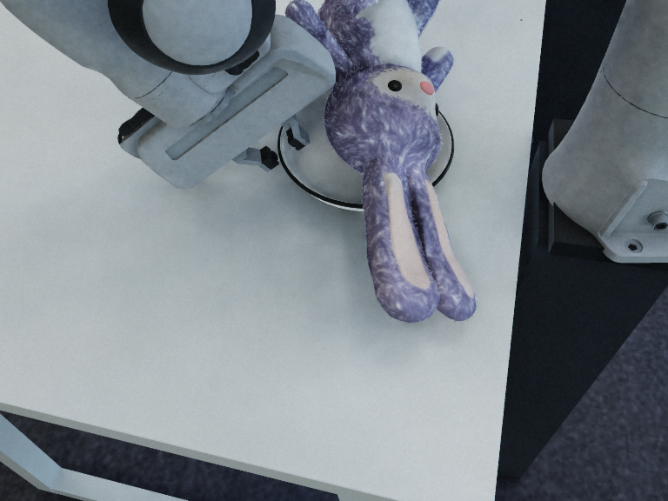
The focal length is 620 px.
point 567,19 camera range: 0.95 m
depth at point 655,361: 1.33 m
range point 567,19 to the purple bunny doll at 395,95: 0.55 m
